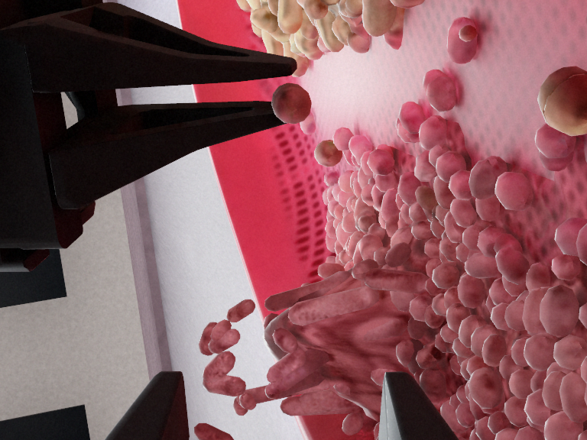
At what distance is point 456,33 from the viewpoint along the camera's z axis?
283 millimetres

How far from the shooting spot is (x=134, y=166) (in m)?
0.273

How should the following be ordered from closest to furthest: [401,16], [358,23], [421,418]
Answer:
[421,418] → [401,16] → [358,23]

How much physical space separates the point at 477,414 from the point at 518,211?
73 mm

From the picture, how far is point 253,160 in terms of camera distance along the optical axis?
539mm

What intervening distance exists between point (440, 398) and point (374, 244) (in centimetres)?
7.1

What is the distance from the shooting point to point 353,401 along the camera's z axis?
1.264ft

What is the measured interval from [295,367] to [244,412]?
39mm

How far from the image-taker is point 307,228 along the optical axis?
0.512 meters

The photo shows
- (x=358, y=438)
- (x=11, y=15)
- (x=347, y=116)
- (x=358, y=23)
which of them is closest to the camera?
(x=11, y=15)

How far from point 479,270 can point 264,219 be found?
244mm

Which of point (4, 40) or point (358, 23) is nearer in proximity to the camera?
point (4, 40)

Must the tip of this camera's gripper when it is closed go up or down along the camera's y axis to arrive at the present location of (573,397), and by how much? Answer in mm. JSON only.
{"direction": "down", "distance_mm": 23}

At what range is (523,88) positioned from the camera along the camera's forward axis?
26.2 cm

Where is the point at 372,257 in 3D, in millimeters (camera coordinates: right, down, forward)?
(34, 16, 371)

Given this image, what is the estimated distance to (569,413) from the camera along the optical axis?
0.231 meters

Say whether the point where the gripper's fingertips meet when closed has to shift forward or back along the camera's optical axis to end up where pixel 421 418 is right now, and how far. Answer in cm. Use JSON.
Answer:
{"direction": "back", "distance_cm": 1.8}

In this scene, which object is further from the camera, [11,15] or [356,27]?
[356,27]

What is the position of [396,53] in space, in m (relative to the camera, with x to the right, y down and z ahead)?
(0.042, -0.067, 0.354)

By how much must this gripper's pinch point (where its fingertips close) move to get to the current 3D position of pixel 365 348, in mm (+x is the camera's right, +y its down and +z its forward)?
(31, 30, 253)

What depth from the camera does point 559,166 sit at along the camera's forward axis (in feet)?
0.795

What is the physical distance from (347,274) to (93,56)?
15.5 centimetres

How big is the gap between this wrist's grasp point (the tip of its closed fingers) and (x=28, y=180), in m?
0.186

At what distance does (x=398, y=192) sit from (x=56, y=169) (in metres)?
0.144

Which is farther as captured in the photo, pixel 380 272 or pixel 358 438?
pixel 358 438

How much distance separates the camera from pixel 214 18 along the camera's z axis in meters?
0.553

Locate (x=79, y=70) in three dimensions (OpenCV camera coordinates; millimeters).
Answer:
(-64, -45, 260)
